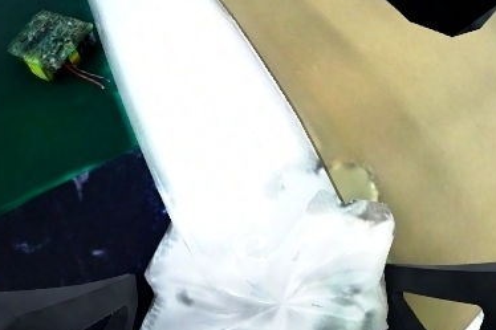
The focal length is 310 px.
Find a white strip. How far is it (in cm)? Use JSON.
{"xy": [196, 133], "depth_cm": 12.6}
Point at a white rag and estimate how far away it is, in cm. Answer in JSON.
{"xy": [231, 314], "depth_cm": 9.9}
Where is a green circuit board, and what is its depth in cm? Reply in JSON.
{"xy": [49, 29], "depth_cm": 15.4}
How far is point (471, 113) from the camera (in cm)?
14.4
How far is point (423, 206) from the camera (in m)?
0.12
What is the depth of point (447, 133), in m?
0.14
